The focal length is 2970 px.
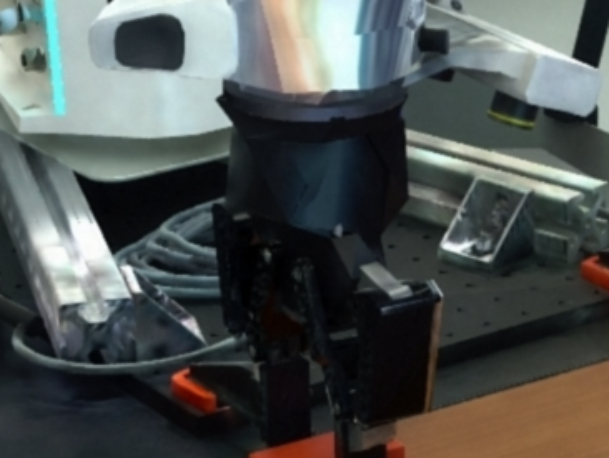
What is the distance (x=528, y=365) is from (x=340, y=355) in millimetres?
402

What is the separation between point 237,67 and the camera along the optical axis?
118.2 cm

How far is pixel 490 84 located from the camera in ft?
3.931

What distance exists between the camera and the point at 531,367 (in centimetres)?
158.4

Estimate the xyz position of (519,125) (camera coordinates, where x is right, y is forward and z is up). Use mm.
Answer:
(87, 1197, 42)

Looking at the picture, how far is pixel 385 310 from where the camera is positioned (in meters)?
1.156

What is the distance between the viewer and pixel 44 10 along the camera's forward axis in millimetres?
1752

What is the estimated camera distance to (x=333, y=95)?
1.162m

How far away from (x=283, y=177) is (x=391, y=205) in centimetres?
4.9

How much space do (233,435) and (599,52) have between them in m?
0.535

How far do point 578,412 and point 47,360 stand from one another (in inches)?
11.69

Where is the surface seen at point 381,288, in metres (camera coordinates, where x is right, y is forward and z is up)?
(0.030, 1.164, -0.024)

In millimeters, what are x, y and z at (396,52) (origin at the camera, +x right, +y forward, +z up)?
(36, 1156, 69)

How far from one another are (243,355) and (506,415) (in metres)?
0.207

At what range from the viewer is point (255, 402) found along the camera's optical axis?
4.830 feet

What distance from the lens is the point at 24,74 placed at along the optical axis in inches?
71.59

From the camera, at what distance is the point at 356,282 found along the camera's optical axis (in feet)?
3.877

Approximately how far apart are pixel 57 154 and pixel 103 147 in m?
0.029
